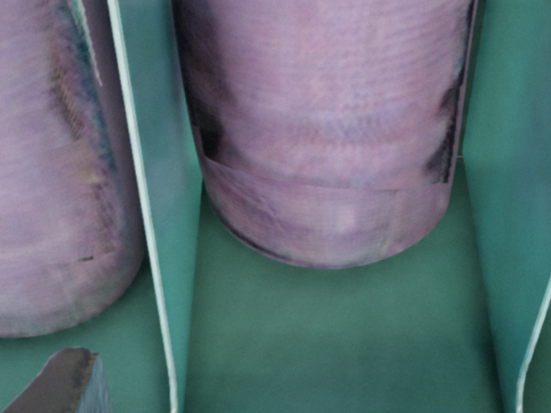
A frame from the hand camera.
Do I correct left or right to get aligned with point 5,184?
Left
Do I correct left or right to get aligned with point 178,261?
Left
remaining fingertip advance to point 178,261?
5 cm
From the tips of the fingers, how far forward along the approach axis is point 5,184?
5 cm
